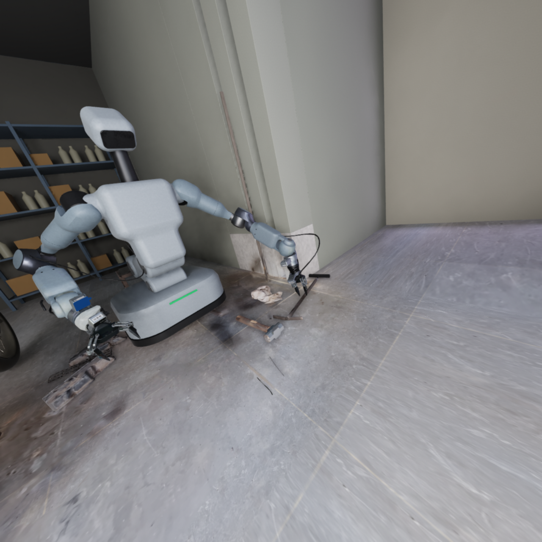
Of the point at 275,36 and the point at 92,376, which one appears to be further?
the point at 275,36

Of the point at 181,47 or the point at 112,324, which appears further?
the point at 181,47

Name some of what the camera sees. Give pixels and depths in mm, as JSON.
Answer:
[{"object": "hammer", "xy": [272, 335], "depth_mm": 892}, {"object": "rough elongated block", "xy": [53, 400], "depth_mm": 809}, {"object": "crumpled beige cloth rag", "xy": [266, 295], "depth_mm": 1254}]

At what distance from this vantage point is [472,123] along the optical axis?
152.0 cm

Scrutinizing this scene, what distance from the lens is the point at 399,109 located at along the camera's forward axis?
179.1 cm

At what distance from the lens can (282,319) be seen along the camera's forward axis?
1028mm

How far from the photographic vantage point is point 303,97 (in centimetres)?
118.6

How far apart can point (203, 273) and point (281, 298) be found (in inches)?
20.24

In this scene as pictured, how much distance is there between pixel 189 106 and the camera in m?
1.523

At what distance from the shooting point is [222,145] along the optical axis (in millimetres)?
1418

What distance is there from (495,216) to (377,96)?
1.431 metres

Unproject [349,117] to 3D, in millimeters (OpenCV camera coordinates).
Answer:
(607, -1186, 1520)

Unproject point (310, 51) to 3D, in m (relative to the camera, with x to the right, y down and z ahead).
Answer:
(0.237, -1.310, 1.176)

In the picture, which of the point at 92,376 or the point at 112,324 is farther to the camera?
the point at 92,376

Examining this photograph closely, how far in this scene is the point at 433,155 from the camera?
174.7cm

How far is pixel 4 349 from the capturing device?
1.249m

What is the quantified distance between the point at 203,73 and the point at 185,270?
1286 mm

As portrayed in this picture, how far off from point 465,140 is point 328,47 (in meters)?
1.295
